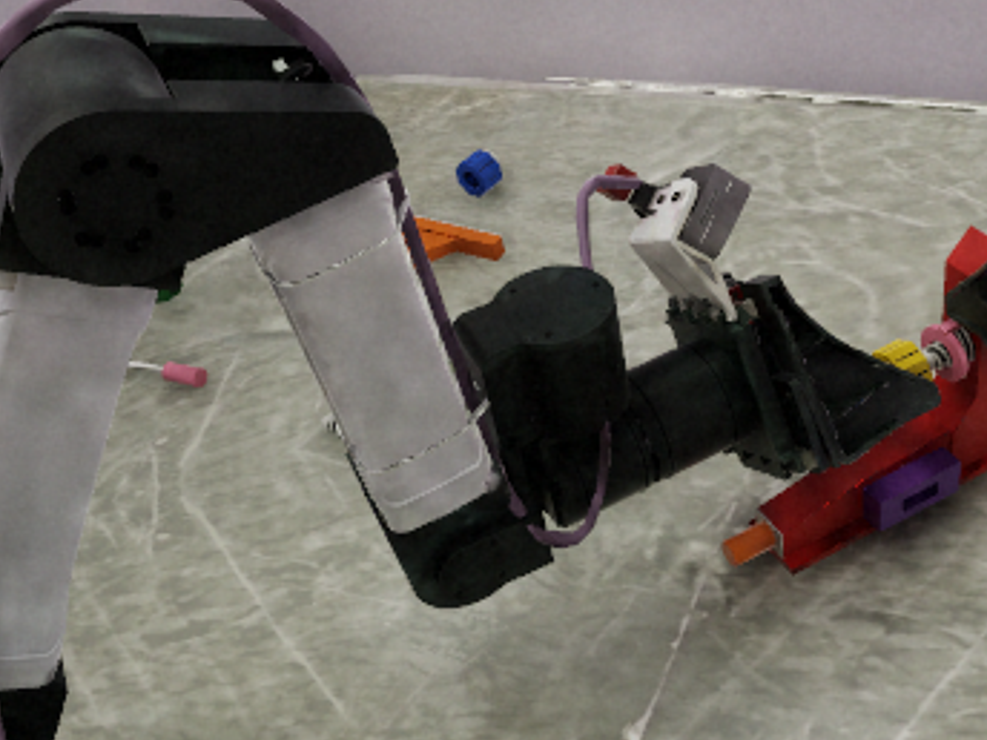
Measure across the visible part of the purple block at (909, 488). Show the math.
True size ~ 5.9 cm
Endpoints: (863, 513), (960, 462)
Size in pixels = sqrt((960 - 863)**2 + (513 - 462)**2) = 110 px
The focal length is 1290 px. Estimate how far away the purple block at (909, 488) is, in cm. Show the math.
Depth = focal length * true size / size in pixels = 1290 * 5.9 / 110 = 69.2 cm
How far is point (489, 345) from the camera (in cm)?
55.6
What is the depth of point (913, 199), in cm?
93.8
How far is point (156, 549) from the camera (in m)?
0.79
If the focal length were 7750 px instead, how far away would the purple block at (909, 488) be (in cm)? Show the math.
Depth = focal length * true size / size in pixels = 7750 * 5.9 / 110 = 415.7 cm
